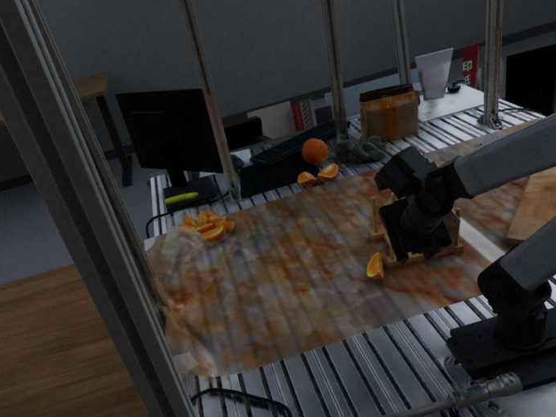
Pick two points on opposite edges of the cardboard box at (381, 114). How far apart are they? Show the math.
Actual size: about 17.4 cm
Edge pixels: (361, 118), (418, 107)
Size in pixels = sqrt((418 - 361)^2 + (118 - 107)^2) = 58 px
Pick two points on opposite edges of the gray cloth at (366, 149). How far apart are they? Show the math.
Actual size: about 15.4 cm
Edge pixels: (335, 154), (386, 147)
Size in pixels = sqrt((386 - 335)^2 + (154 - 147)^2) = 51 px
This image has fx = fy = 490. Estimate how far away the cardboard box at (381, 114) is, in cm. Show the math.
Depth = focal length * actual size / size in pixels = 490 * 17.4 / 58 = 147.0 cm
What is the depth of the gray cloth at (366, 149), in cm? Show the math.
Depth = focal length * actual size / size in pixels = 490 * 15.4 / 51 = 148.0 cm
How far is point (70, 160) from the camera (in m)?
0.27
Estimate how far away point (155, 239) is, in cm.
138.7
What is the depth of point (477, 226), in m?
1.08
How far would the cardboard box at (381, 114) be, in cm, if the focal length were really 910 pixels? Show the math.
Depth = focal length * actual size / size in pixels = 910 * 17.4 / 58 = 273.0 cm
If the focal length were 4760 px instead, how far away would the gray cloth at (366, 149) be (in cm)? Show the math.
Depth = focal length * actual size / size in pixels = 4760 * 15.4 / 51 = 1437.3 cm
